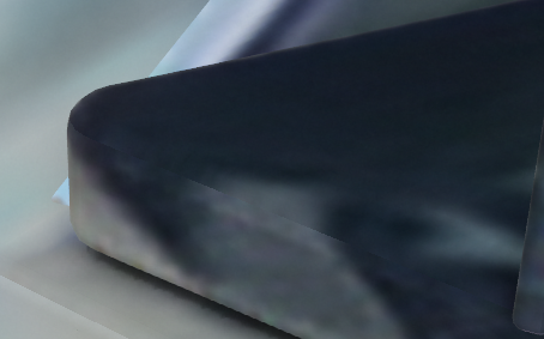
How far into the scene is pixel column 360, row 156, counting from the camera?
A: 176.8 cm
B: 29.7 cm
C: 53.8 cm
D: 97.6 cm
C
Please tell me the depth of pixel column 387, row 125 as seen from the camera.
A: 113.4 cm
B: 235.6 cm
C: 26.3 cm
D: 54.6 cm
D
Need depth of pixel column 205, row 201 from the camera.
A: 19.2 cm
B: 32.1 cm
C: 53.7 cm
C
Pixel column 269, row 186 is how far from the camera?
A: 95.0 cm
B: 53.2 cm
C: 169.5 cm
B
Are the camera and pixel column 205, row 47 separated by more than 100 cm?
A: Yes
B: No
B
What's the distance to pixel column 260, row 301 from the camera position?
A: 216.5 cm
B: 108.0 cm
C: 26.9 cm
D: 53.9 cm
D
